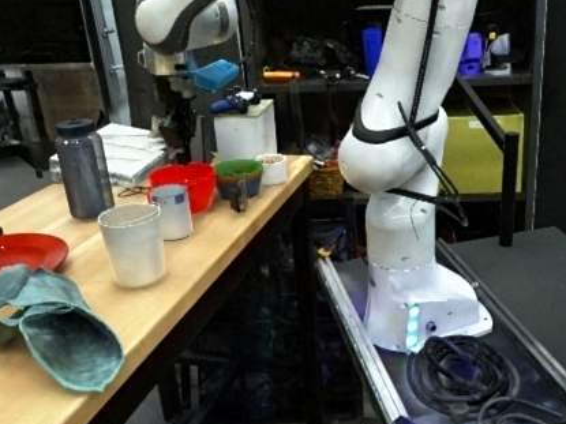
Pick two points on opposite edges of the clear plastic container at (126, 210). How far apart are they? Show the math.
Physical span ≈ 9.7 cm
Edge pixels: (98, 220), (159, 208)
Span in the image = sqrt((159 - 98)^2 + (220 - 208)^2) = 62 px
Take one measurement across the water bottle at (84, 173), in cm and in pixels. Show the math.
Physical span ≈ 17.8 cm
Edge pixels: (77, 135), (93, 218)
Span in the image = sqrt((93 - 77)^2 + (218 - 135)^2) = 85 px
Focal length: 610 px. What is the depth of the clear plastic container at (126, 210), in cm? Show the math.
Depth = focal length * physical span / span in the image = 610 * 9.7 / 62 = 95.4 cm
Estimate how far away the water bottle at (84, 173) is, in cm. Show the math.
Depth = focal length * physical span / span in the image = 610 * 17.8 / 85 = 127.7 cm
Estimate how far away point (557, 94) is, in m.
1.89
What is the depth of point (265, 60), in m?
2.17
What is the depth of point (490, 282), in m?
1.19
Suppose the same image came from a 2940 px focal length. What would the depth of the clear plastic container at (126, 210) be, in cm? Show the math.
Depth = focal length * physical span / span in the image = 2940 * 9.7 / 62 = 460.0 cm
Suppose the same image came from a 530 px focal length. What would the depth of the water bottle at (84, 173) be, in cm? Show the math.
Depth = focal length * physical span / span in the image = 530 * 17.8 / 85 = 111.0 cm
